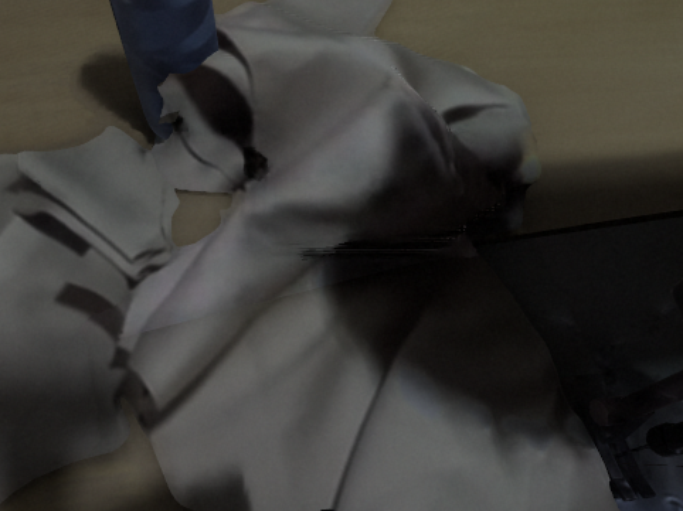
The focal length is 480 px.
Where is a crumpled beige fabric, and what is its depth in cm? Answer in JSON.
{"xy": [481, 459], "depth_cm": 16.5}
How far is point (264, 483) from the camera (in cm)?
16.0
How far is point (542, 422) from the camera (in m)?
0.17
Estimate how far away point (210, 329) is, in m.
0.18
